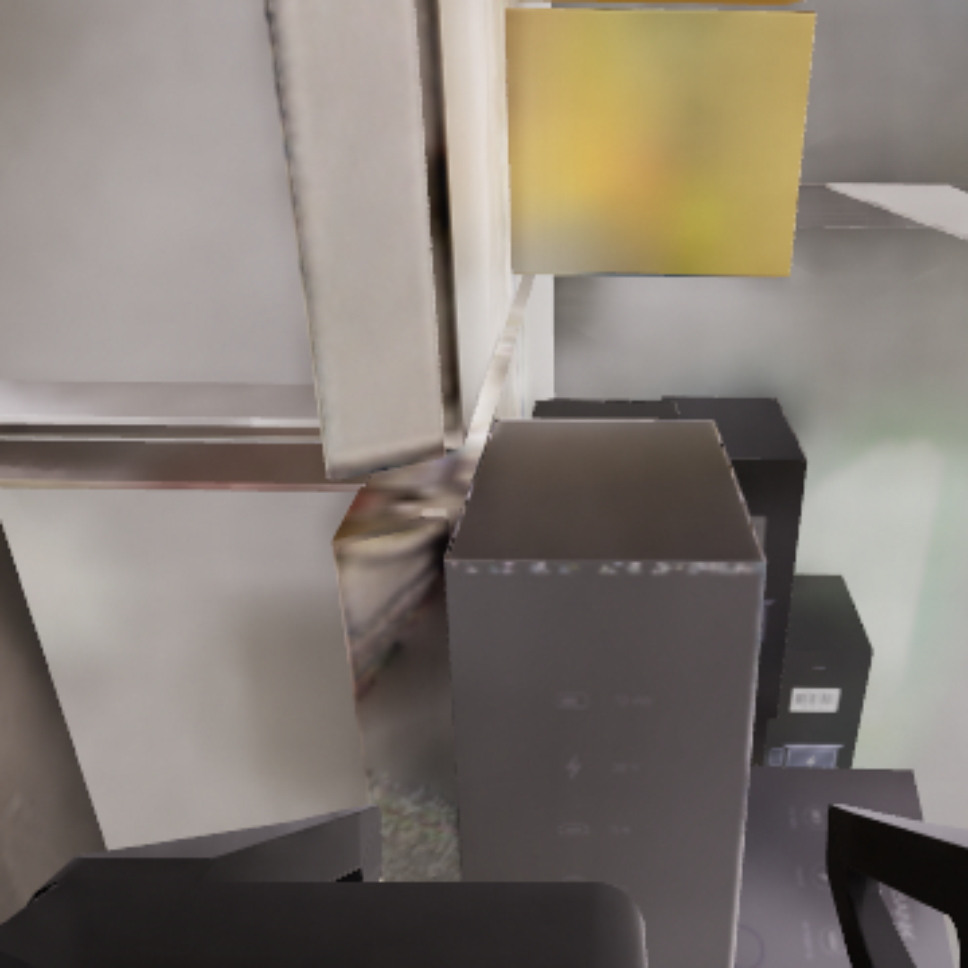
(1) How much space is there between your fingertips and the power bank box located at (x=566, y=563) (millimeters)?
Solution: The gap is 56 millimeters.
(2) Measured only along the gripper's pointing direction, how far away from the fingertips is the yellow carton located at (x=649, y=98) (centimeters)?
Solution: 17.1 centimeters from the fingertips.
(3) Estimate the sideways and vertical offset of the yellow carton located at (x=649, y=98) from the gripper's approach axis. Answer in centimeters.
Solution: The in-plane displacement from the gripper axis to the yellow carton located at (x=649, y=98) amounts to 1.7 centimeters to the right and 18.8 centimeters up.
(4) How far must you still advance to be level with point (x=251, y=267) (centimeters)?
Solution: That'd be 8.9 centimeters.
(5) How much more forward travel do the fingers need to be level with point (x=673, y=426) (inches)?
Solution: Looks like 4.5 inches.
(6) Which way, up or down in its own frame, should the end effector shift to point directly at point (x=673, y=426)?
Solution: To aim directly at point (x=673, y=426), the end effector must shift, in its own frame, up.
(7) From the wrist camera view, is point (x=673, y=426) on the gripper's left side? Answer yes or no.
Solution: No
